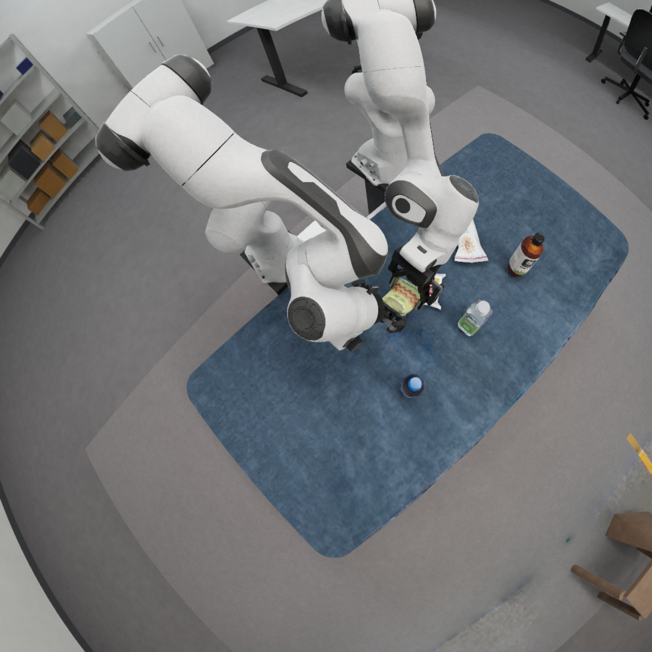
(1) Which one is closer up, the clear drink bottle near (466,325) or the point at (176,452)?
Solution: clear drink bottle near (466,325)
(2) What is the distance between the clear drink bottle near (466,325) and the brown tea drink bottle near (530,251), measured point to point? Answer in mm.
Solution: 270
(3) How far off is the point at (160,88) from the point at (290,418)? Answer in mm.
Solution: 837
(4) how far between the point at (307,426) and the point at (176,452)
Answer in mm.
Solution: 1235
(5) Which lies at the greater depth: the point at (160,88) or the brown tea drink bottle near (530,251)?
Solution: brown tea drink bottle near (530,251)
